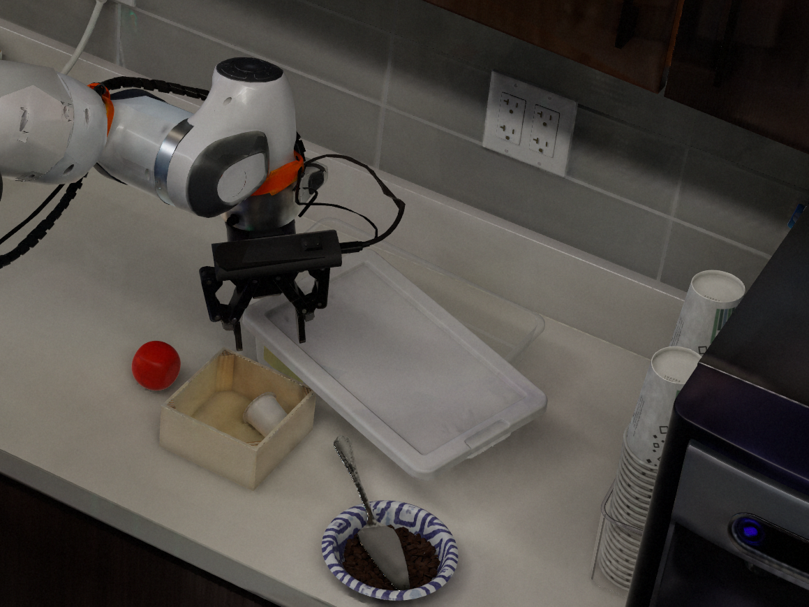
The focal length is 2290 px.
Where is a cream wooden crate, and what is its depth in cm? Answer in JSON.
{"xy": [197, 419], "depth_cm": 271.9}
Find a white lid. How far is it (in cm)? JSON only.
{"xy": [353, 345], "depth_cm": 267.4}
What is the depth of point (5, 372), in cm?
276.4
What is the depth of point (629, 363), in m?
2.885
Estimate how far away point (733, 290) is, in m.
2.478
